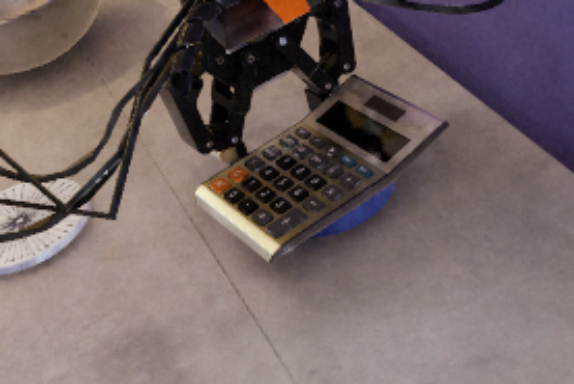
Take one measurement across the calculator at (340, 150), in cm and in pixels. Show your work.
Actual span ≈ 14.5 cm
Edge pixels: (230, 231), (409, 101)
Span in the image = sqrt((409 - 230)^2 + (231 - 101)^2) = 221 px
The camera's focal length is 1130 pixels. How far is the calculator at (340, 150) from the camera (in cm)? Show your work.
Distance from the camera = focal length * actual span / span in the image = 1130 * 14.5 / 221 = 74.1 cm
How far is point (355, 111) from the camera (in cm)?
76.1
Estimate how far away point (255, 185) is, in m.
0.730
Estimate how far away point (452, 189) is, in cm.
74.0
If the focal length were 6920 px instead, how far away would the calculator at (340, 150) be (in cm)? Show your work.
Distance from the camera = focal length * actual span / span in the image = 6920 * 14.5 / 221 = 454.0 cm
